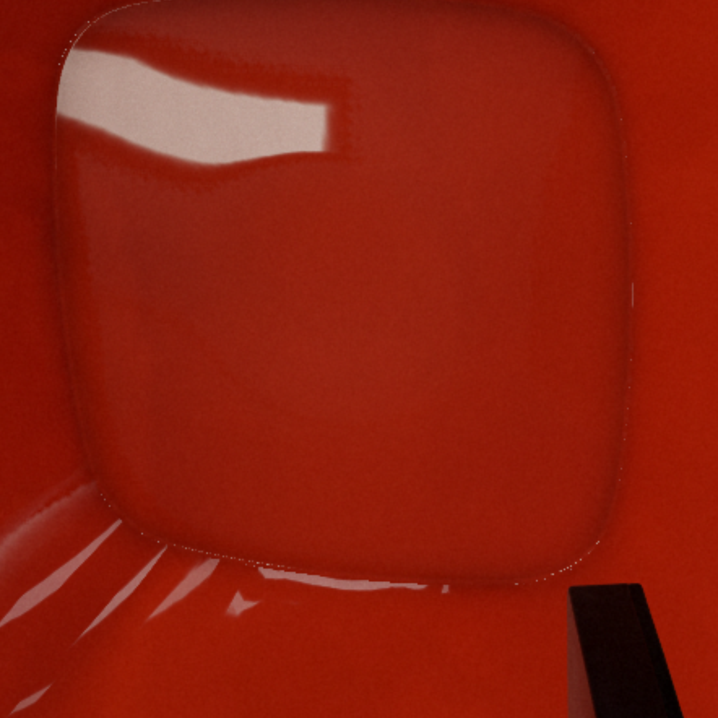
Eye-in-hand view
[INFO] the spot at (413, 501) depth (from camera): 32.6 cm.
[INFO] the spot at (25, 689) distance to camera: 33.1 cm.
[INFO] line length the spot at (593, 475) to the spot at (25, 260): 10.8 cm.
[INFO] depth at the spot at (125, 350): 33.5 cm.
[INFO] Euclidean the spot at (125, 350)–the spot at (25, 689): 6.4 cm.
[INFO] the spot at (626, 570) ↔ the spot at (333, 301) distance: 6.9 cm.
